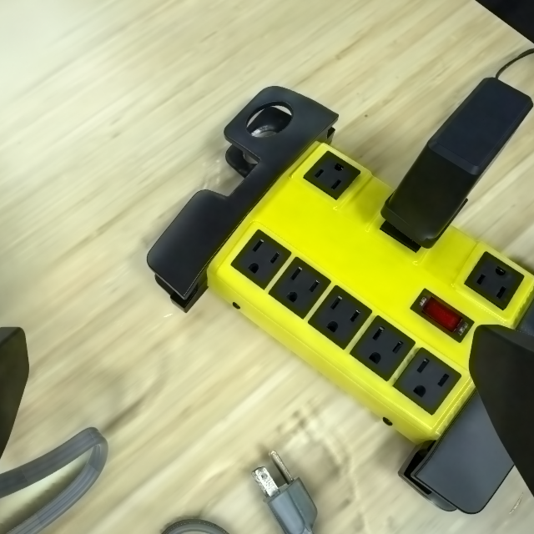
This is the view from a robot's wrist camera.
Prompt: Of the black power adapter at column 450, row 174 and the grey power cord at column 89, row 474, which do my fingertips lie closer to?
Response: Looks like the black power adapter.

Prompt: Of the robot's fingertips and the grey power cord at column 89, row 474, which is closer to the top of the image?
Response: The robot's fingertips are closer to the top edge than the grey power cord at column 89, row 474.

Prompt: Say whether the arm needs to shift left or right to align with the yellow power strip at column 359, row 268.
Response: right

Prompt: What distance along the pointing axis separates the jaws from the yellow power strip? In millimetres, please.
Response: 211mm ahead.

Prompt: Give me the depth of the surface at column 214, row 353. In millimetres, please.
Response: 363mm from the camera.

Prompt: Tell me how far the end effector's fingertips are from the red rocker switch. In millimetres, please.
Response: Approximately 239mm.

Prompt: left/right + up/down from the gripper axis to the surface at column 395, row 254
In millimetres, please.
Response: Shift 101mm right and 54mm down.

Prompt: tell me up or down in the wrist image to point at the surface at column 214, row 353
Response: That's a move down.

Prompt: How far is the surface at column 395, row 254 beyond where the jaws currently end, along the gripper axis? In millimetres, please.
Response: The surface at column 395, row 254: 216mm.

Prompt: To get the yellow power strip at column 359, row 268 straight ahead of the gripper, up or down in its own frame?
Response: It's down.

